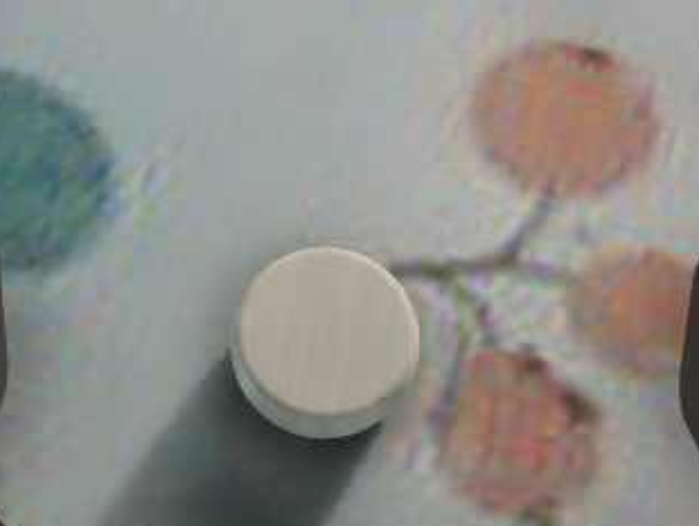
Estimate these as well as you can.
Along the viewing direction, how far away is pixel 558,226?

About 16.8 cm.

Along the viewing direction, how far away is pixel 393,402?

About 15.0 cm.

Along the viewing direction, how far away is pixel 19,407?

About 15.6 cm.

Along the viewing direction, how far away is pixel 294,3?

About 18.0 cm.

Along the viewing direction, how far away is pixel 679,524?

About 15.4 cm.

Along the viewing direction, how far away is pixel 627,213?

About 16.9 cm.

